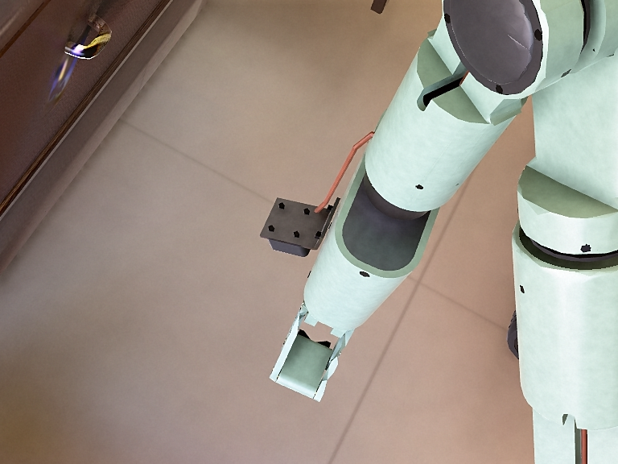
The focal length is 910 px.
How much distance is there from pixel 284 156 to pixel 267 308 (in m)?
0.22

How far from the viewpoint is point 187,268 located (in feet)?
3.73

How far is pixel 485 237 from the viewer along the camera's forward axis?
1235 mm

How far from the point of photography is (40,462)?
1008 mm

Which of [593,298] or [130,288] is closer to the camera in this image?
[593,298]

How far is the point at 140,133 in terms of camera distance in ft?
3.96

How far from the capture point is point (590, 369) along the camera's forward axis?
0.40 meters

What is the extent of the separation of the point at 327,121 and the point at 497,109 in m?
0.93

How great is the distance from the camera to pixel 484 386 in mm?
1142

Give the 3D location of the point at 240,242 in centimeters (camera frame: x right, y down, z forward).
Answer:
(-8.8, 1.4, 116.5)

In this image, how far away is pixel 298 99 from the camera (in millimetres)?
1274

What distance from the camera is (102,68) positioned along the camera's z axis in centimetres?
100.4

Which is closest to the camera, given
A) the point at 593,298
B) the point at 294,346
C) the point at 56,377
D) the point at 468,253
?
the point at 593,298

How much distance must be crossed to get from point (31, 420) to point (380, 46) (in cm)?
71.4

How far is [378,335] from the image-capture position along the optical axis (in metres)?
1.15

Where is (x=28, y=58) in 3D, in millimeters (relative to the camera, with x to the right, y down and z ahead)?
(-252, -156, 816)

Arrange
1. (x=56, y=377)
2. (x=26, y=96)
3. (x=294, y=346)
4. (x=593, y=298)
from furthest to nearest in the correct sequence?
(x=56, y=377), (x=26, y=96), (x=294, y=346), (x=593, y=298)

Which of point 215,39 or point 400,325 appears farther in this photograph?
point 215,39

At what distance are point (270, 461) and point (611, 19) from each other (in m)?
0.83

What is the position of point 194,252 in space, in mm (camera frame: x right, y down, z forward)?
(-145, 26, 1148)

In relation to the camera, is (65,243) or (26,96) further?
(65,243)

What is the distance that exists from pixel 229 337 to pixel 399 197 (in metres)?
0.73
